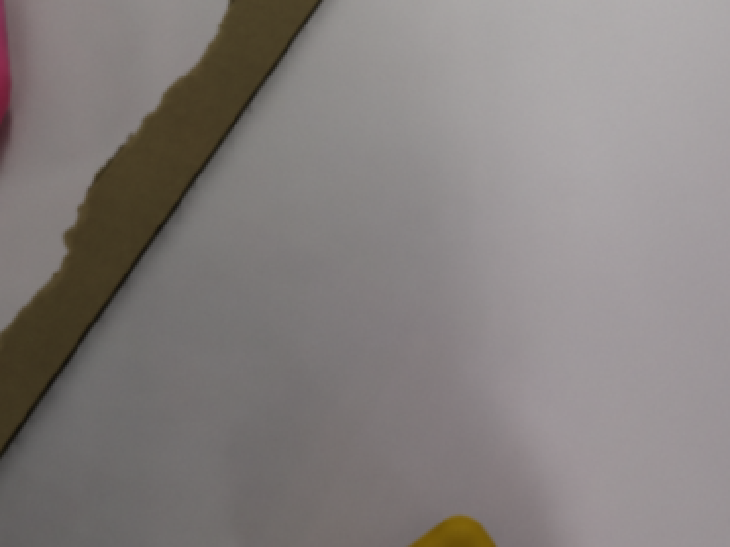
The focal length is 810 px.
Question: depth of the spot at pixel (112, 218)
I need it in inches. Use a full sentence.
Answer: The distance from the camera to the spot at pixel (112, 218) is 10.9 in.

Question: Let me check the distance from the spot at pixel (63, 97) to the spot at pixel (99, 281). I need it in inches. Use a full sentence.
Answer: The distance separating the spot at pixel (63, 97) and the spot at pixel (99, 281) is roughly 2.9 in.

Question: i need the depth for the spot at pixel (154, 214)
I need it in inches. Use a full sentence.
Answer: Looking through the camera, the spot at pixel (154, 214) is about 10.9 in away.

